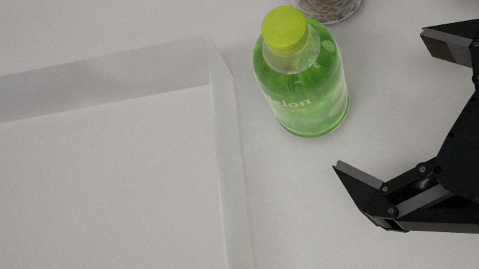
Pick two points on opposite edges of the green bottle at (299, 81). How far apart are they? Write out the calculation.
Real span ≈ 6.0 cm
Opposite edges: (264, 95), (342, 65)
Span in pixels = √((342 − 264)² + (95 − 65)²) = 84 px
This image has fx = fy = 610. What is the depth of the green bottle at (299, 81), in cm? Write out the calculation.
Depth = focal length × real span ÷ span in pixels = 610 × 6.0 ÷ 84 = 43.6 cm
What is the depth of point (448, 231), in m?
0.353
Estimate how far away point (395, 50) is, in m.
0.532
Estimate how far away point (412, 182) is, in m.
0.361
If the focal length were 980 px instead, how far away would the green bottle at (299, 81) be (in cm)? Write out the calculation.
Depth = focal length × real span ÷ span in pixels = 980 × 6.0 ÷ 84 = 70.0 cm
